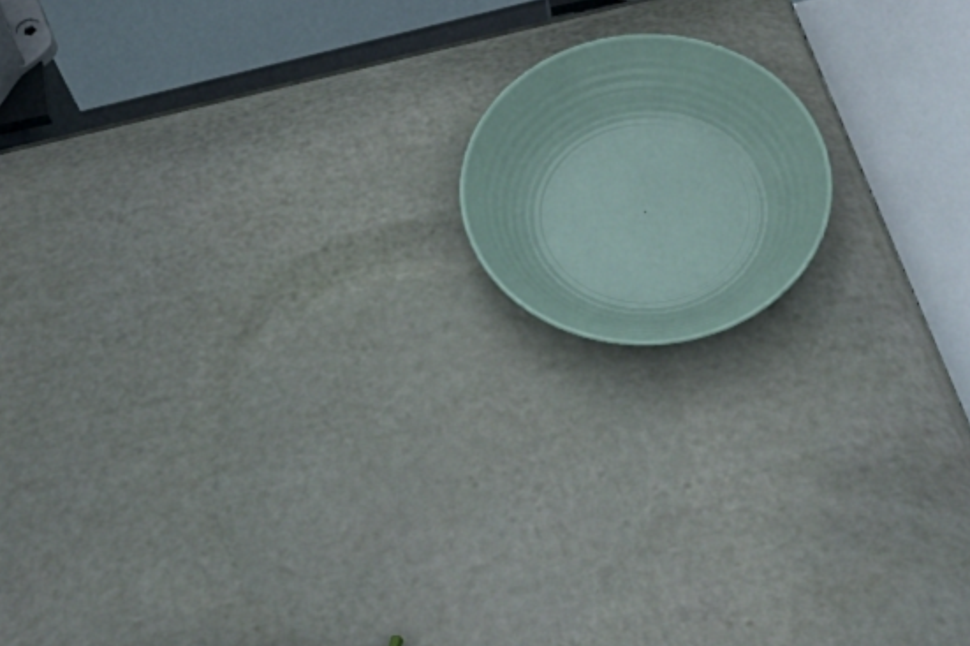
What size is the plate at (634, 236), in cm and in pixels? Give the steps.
Actual size ≈ 19.5 cm
Edges: (459, 189), (832, 189)
Apparent size = 832 - 459 = 373 px
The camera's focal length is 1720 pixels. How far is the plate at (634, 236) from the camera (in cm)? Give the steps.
Depth = focal length · actual size / apparent size = 1720 · 19.5 / 373 = 89.9 cm
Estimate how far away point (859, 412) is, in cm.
87.3
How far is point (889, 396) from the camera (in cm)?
87.7
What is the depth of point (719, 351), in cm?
89.0
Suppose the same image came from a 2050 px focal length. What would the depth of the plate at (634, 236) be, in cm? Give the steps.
Depth = focal length · actual size / apparent size = 2050 · 19.5 / 373 = 107.2 cm
